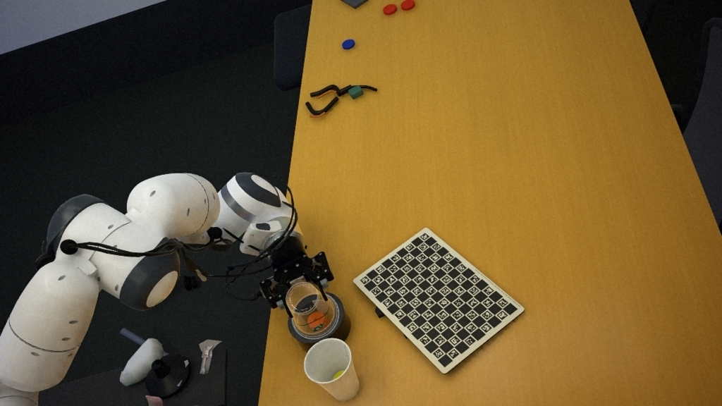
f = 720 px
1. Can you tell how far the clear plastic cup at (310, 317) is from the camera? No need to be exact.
4 feet
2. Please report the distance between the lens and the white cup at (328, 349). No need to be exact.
4 feet
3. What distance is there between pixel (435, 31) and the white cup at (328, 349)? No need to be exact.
3 feet
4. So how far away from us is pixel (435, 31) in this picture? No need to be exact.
7 feet
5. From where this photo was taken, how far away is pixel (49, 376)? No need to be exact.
4 feet
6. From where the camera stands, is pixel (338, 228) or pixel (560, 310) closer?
pixel (560, 310)
